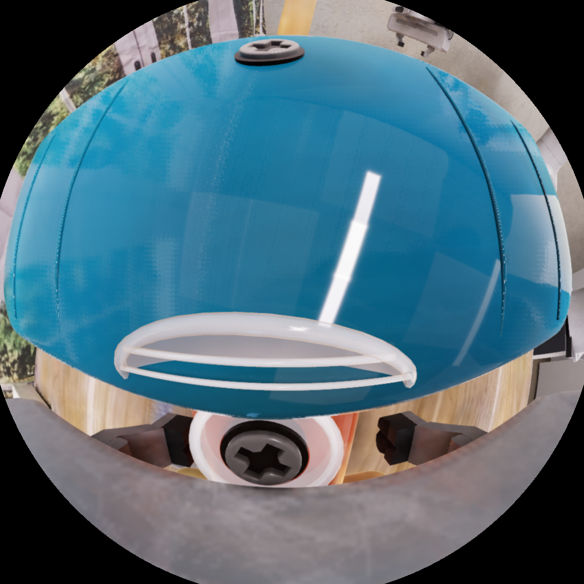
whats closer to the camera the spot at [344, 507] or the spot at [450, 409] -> The spot at [344, 507]
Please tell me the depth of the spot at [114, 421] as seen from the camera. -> 5.2 in
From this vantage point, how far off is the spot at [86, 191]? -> 1.0 in
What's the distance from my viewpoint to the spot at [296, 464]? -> 1.2 in
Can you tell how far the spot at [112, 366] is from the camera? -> 1.1 in
